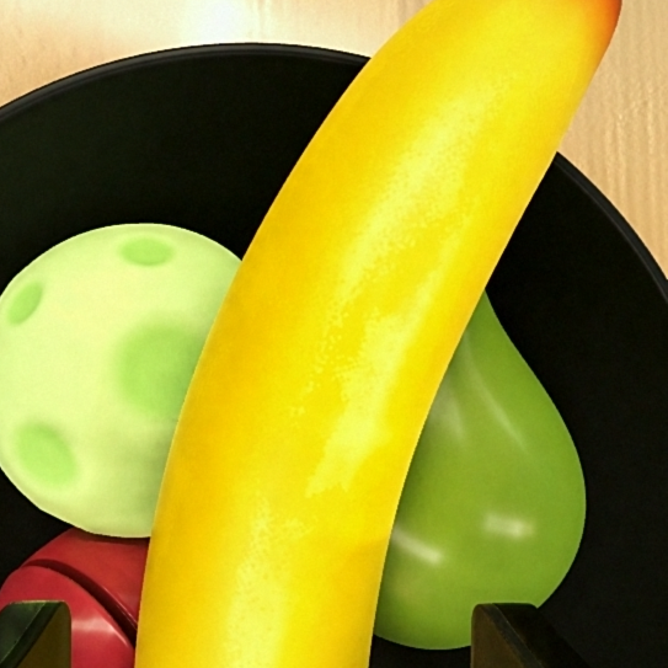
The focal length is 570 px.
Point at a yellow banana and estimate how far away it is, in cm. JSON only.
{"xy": [277, 646], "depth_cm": 6.8}
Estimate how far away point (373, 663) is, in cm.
15.1
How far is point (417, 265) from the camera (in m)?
0.066
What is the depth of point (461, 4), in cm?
7.3
